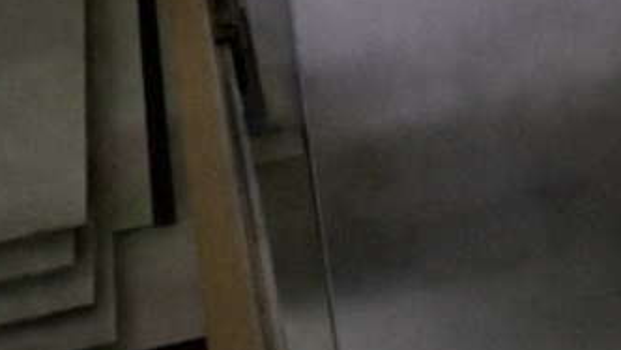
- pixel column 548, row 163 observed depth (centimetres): 50.7
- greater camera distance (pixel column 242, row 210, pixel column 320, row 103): pixel column 320, row 103
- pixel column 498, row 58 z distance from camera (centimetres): 44.5
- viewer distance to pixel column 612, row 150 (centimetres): 50.9
